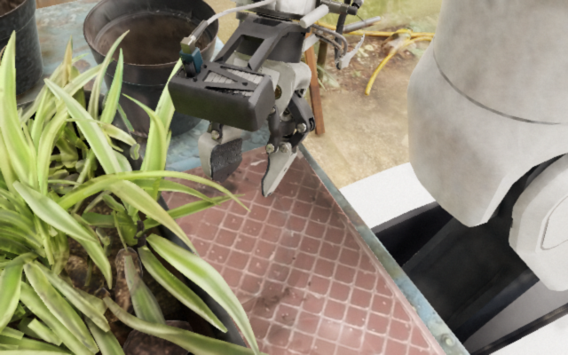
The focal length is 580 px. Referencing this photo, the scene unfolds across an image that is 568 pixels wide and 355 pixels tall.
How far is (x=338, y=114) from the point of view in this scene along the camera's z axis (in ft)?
6.316

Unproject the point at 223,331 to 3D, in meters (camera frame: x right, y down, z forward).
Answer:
(-0.044, 0.111, 0.416)

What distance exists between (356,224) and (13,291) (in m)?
0.395

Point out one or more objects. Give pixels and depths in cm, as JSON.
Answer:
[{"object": "spider plant", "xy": [133, 236], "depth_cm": 48.4}]

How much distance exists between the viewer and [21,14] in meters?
0.715

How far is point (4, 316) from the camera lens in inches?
15.99

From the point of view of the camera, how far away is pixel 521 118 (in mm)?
572

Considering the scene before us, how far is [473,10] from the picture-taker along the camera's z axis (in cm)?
53.8

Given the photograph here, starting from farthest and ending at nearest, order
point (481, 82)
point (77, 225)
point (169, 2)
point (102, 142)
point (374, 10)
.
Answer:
point (374, 10) → point (169, 2) → point (481, 82) → point (102, 142) → point (77, 225)

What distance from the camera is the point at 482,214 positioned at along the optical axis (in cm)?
67.7

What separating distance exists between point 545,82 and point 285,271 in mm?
320

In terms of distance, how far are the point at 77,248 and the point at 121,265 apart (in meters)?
0.081

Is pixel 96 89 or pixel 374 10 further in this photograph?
pixel 374 10

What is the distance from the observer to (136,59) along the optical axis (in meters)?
0.800

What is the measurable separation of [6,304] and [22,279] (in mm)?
47

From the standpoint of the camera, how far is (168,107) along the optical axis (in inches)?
20.31

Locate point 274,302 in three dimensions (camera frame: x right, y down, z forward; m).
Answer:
(-0.010, 0.130, 0.605)

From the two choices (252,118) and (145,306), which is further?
(145,306)
